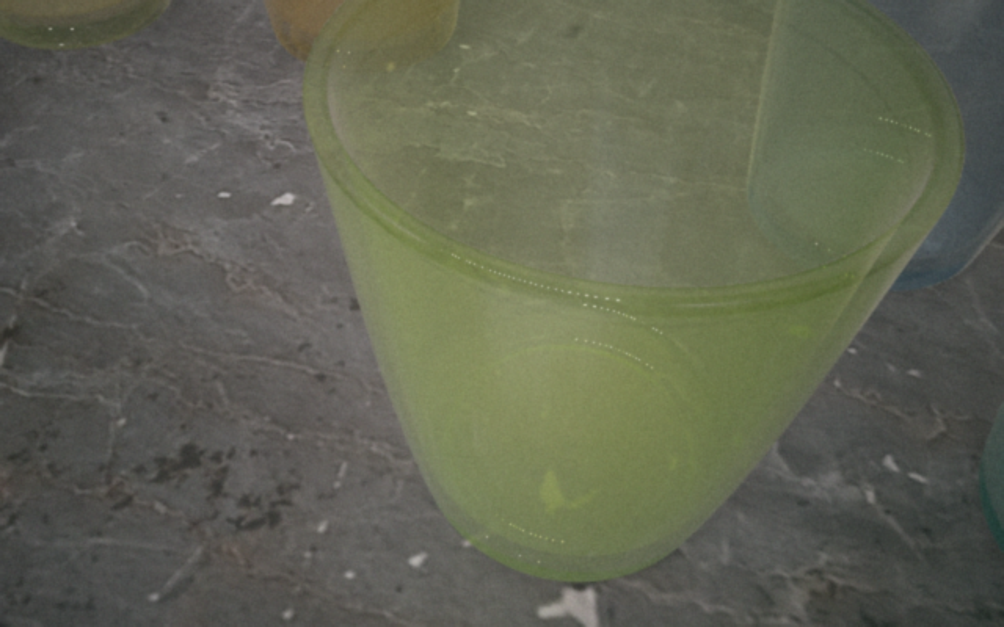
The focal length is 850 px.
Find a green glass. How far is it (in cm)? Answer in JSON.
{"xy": [697, 181], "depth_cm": 16.2}
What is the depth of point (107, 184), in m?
0.233
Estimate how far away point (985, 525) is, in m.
0.172
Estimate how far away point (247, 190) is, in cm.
23.3
